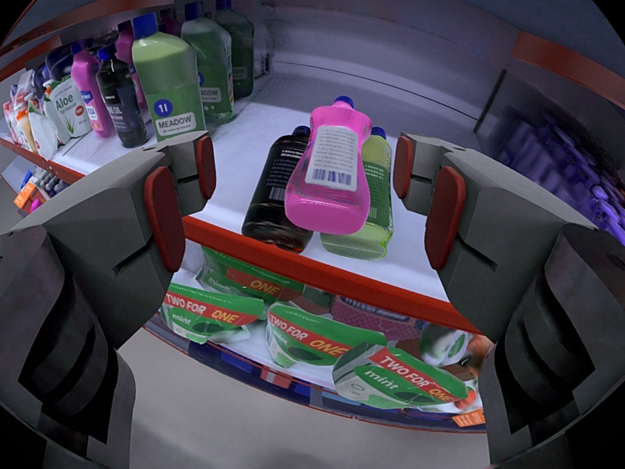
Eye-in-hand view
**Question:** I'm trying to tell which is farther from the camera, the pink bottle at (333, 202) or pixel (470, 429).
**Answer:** pixel (470, 429)

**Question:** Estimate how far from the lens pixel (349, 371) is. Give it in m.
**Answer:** 0.336

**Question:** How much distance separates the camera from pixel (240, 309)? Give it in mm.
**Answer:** 371

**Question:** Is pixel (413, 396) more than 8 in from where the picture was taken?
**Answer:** yes

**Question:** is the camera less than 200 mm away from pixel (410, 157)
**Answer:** yes

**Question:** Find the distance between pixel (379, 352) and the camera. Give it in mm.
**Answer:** 313

